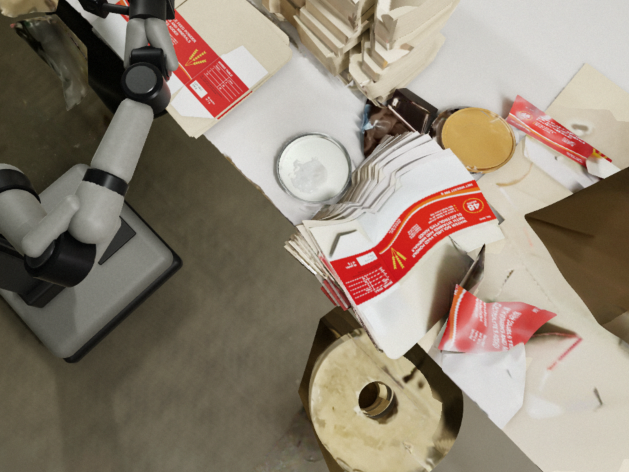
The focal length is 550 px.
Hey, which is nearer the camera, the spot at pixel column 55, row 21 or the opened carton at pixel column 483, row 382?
opened carton at pixel column 483, row 382

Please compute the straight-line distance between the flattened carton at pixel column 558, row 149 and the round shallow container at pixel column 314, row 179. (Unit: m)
0.485

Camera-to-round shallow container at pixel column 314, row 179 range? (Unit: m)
1.086

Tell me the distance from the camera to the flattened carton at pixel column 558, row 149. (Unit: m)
1.091

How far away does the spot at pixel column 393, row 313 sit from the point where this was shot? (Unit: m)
0.986

